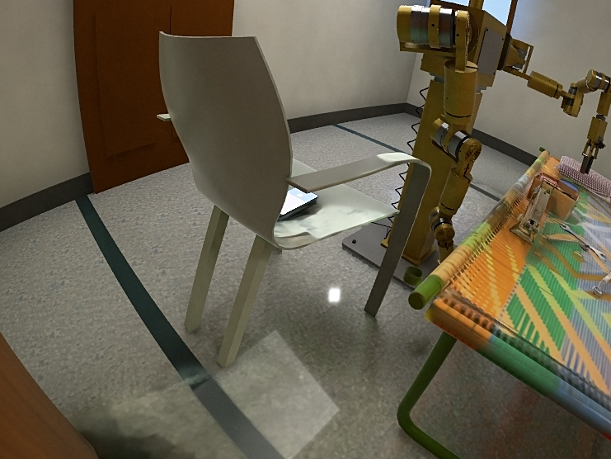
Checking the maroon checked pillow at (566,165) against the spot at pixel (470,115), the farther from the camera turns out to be the maroon checked pillow at (566,165).
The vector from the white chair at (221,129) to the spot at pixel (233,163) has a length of 7.2 centimeters.
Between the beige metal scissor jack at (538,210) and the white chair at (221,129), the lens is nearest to the white chair.
